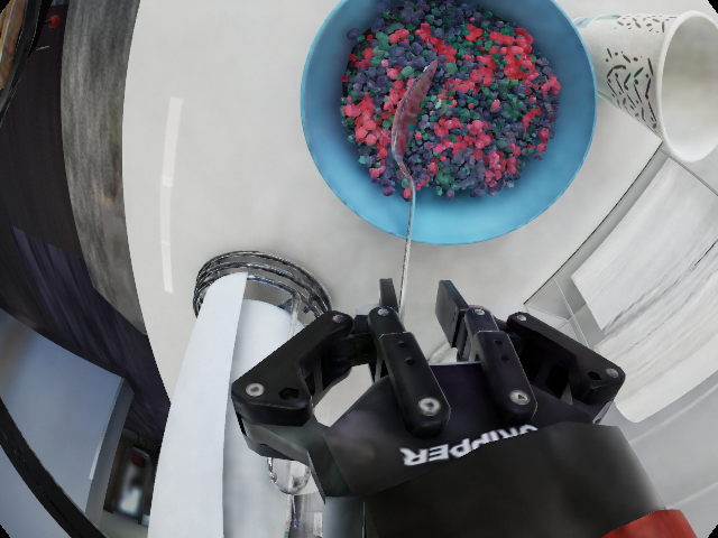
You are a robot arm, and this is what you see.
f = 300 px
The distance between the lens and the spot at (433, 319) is 36.3 cm.
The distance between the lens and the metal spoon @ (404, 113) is 16.5 cm.
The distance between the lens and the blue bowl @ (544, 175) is 17.7 cm.
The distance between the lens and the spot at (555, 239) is 27.3 cm.
